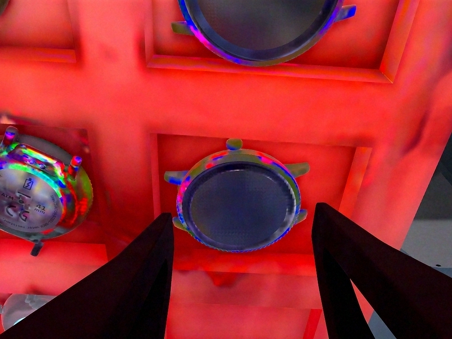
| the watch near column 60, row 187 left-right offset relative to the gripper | 2.4 inches left |
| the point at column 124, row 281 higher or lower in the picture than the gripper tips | lower |
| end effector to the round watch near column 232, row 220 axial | 0.3 inches |
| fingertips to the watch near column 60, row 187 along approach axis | 0.4 inches |
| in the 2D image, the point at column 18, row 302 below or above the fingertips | below |
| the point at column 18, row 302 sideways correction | 3.7 inches left |
